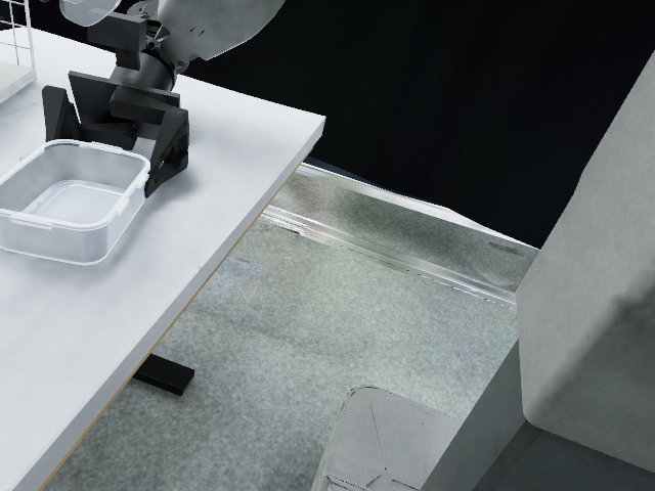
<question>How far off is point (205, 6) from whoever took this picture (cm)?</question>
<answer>48.4 cm.</answer>
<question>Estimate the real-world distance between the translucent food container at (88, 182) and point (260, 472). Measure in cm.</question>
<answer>69.8 cm.</answer>
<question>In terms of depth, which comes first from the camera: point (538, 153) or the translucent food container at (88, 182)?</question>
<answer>The translucent food container at (88, 182).</answer>
